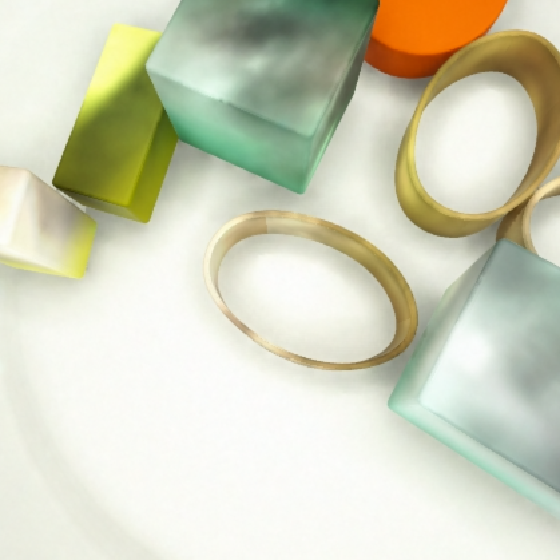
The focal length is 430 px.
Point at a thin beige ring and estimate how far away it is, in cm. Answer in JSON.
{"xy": [400, 286], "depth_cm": 8.6}
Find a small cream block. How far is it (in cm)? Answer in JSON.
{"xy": [22, 206], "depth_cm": 7.9}
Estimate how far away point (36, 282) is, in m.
0.11
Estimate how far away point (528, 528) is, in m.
0.09
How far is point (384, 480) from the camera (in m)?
0.09
